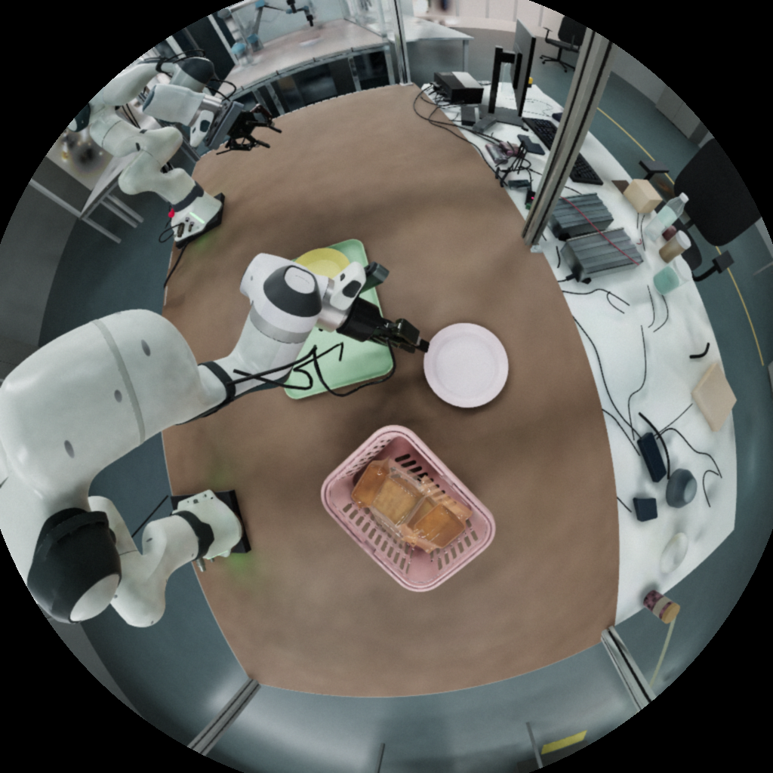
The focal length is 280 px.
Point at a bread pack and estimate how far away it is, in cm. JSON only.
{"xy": [388, 500], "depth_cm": 49.9}
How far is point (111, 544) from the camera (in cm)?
12.2
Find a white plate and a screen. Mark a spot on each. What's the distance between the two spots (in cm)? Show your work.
White plate: at (475, 359), depth ≈ 59.9 cm
Screen: at (507, 115), depth ≈ 71.8 cm
Difference across the image ≈ 111.9 cm
Depth difference = 71.8 − 59.9 = 11.9 cm
Distance = √(difference across the image² + depth difference²) = √(111.9² + 11.9²) = 112.5 cm
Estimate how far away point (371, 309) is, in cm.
48.2
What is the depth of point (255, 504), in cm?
62.2
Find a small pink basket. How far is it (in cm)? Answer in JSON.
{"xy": [423, 565], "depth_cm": 47.9}
